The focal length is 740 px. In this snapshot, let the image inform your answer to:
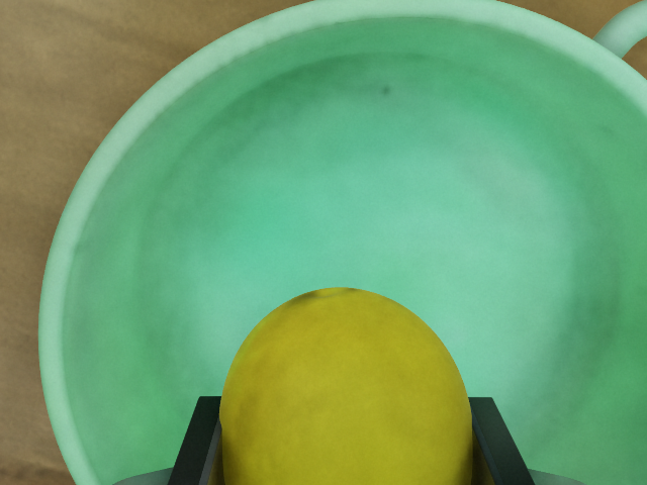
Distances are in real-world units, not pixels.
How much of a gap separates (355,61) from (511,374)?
10.1cm

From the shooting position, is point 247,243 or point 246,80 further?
point 247,243

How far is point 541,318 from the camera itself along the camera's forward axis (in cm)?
21.2

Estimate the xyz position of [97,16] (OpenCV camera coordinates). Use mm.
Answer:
(-59, -59, 193)

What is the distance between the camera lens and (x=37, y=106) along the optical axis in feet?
0.651

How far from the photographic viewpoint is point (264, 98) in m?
0.193

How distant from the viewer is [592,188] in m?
0.197

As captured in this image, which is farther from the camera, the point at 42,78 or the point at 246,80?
the point at 42,78

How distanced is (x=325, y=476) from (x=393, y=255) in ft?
0.302

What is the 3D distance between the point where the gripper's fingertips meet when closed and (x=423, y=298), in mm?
61

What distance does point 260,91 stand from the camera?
190mm

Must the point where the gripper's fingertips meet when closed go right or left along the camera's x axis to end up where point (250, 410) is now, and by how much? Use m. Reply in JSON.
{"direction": "left", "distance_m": 0.018}

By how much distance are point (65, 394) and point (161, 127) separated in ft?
0.202

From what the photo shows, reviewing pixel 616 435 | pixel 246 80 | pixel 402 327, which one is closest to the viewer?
pixel 402 327

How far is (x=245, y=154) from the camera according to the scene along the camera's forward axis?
0.653ft

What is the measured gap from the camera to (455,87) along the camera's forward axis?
0.194 meters

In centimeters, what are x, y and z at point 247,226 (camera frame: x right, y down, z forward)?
(-2.1, -0.4, 20.4)

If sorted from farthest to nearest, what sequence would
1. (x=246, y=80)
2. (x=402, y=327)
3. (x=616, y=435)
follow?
1. (x=616, y=435)
2. (x=246, y=80)
3. (x=402, y=327)

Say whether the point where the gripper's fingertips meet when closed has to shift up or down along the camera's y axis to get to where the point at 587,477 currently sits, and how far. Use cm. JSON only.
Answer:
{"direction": "down", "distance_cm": 2.0}

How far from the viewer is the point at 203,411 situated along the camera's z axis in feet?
0.480

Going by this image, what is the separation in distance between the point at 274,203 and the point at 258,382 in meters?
0.079

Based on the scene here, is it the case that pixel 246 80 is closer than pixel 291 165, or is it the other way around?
pixel 246 80

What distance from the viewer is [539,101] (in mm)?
185

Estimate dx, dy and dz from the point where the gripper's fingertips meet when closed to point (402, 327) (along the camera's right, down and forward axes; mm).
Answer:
(10, -26, -24)

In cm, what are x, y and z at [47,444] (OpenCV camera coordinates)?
(-8.4, 6.1, 22.3)

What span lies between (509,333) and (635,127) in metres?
0.077
